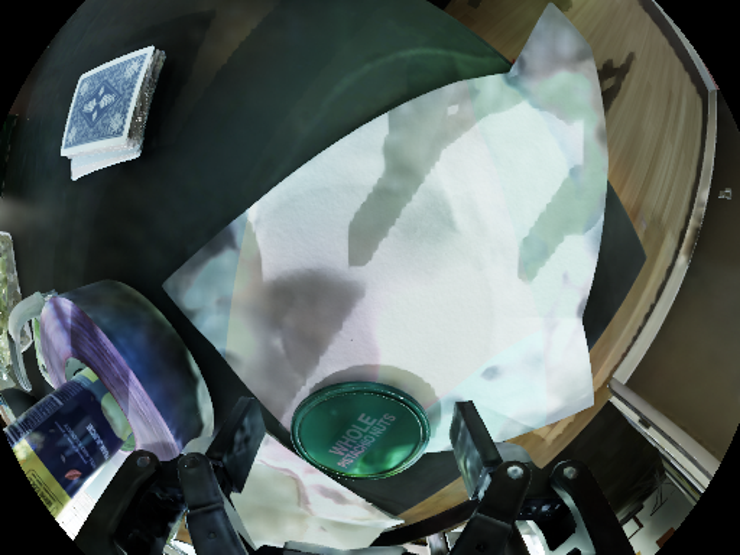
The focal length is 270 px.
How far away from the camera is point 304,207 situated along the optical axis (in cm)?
12.4

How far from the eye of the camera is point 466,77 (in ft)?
0.366

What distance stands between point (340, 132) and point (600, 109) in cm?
14.6

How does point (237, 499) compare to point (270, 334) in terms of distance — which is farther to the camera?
point (237, 499)

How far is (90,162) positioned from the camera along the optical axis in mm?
103

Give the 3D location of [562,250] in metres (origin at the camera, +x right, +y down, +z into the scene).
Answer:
(0.100, -0.014, 0.117)

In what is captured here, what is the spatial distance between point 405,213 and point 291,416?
0.136 metres

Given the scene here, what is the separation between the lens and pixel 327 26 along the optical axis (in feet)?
0.339

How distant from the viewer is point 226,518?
4.1cm

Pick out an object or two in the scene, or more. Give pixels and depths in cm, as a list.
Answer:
- green round lid (360, 421): 14.5 cm
- white napkin (484, 231): 12.7 cm

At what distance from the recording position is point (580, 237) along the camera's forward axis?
111 millimetres

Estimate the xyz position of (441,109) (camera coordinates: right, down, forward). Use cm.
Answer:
(3.2, -7.6, 10.4)

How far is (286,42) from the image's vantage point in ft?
0.344

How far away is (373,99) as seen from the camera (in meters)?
0.114

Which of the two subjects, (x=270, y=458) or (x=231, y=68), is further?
(x=270, y=458)

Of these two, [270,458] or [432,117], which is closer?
[432,117]

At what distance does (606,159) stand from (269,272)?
0.190 meters

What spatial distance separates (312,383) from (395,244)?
0.089m
